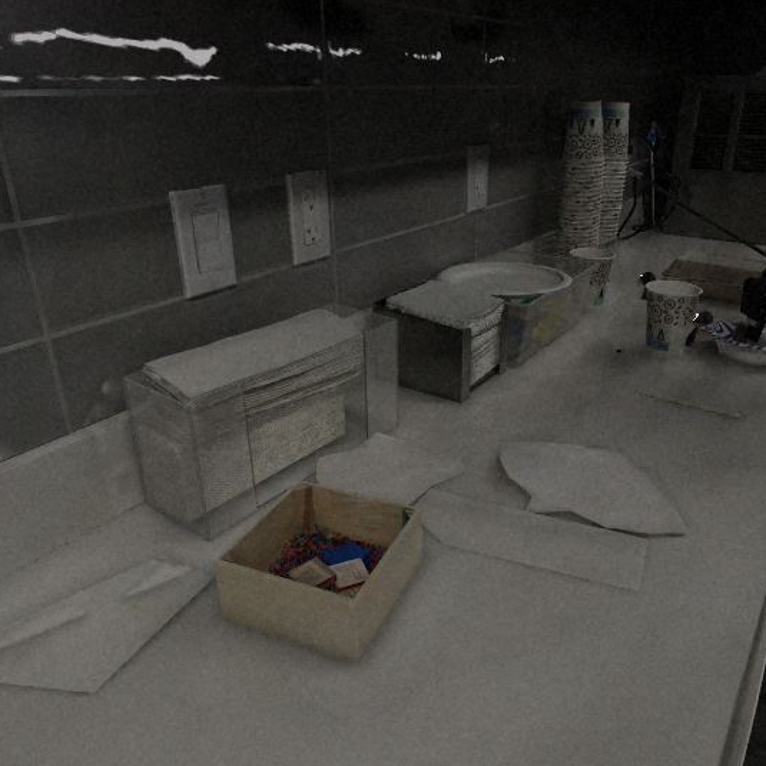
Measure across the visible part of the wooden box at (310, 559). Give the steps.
Actual size ≈ 15.1 cm
Opposite edges: (239, 536), (403, 590)
Size in the image = √((403 − 239)² + (590 − 536)²) = 173 px
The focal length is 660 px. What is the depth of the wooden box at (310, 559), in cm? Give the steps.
Distance from the camera = focal length × actual size ÷ size in the image = 660 × 15.1 ÷ 173 = 57.6 cm
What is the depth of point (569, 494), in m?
0.717
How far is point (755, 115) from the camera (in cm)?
179.1
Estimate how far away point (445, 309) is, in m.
0.938
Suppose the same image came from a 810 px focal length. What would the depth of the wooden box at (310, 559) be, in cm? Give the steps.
Distance from the camera = focal length × actual size ÷ size in the image = 810 × 15.1 ÷ 173 = 70.7 cm
